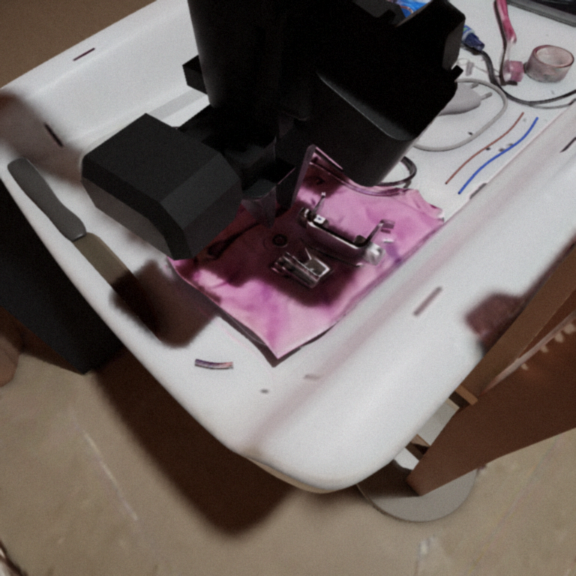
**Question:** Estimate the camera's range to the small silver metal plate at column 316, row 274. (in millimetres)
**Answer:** ~291 millimetres

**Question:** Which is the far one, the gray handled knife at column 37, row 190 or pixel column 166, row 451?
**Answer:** Pixel column 166, row 451

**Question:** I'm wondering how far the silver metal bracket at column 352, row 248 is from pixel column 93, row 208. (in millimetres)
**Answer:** ~200 millimetres

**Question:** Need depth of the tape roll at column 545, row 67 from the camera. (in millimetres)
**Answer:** ~416 millimetres

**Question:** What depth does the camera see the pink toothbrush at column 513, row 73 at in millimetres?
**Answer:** ~416 millimetres

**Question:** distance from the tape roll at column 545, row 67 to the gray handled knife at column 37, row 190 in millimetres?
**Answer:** ~468 millimetres

